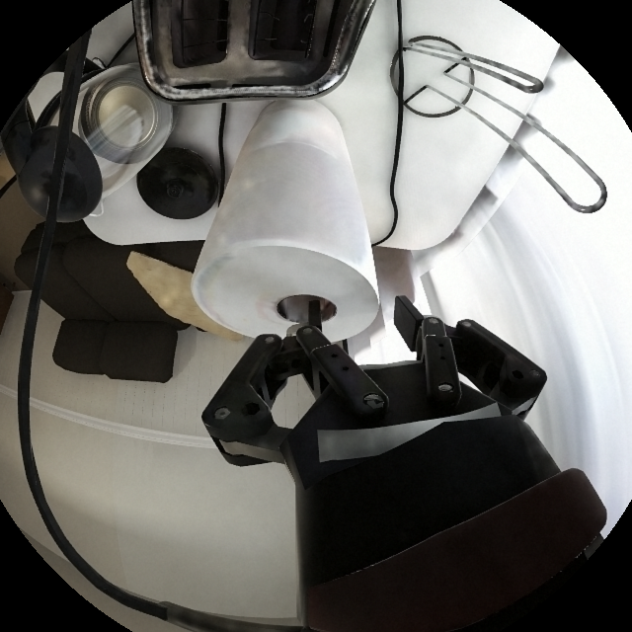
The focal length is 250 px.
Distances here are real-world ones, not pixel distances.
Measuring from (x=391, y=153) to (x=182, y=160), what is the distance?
1.035 ft

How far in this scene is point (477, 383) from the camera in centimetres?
10.8

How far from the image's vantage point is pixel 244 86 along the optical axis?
10.8 centimetres

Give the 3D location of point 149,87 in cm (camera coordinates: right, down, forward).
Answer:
(-11.1, -15.2, 9.0)

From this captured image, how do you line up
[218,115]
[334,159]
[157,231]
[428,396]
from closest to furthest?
1. [428,396]
2. [334,159]
3. [218,115]
4. [157,231]

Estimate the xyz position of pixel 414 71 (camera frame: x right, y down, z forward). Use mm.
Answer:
(126, -312, 195)

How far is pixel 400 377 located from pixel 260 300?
3.88 inches

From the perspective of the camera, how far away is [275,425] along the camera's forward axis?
0.081m

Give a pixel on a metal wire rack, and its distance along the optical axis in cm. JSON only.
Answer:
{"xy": [526, 154], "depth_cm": 11.2}

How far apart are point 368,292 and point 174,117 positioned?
13.26 inches

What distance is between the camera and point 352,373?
0.085m

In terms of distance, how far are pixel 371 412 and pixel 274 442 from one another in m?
0.033

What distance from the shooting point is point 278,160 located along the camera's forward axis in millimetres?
149

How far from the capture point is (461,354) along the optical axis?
0.120 metres

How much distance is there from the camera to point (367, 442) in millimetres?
63

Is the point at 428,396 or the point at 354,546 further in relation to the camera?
the point at 428,396

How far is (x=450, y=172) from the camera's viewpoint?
0.337 metres

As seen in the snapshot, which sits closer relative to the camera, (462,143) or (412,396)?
(412,396)
